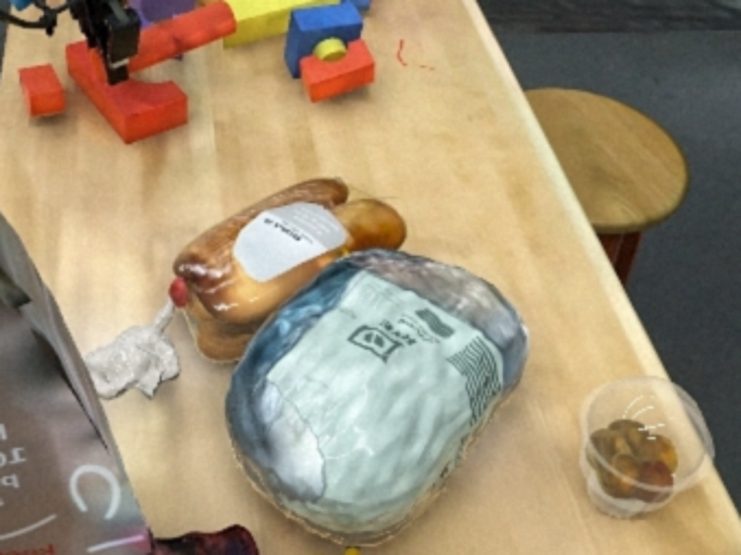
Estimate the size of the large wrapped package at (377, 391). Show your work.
True size: about 17.5 cm
Endpoints: (272, 312), (467, 458)
Size in pixels = sqrt((467 - 272)^2 + (458 - 312)^2) = 244 px
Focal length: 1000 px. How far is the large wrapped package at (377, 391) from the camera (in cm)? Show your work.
Depth = focal length * true size / size in pixels = 1000 * 17.5 / 244 = 71.7 cm
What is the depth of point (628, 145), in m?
1.594
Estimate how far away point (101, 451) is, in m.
0.587
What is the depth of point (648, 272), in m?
2.319
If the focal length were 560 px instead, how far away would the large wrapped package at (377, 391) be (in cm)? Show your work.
Depth = focal length * true size / size in pixels = 560 * 17.5 / 244 = 40.2 cm
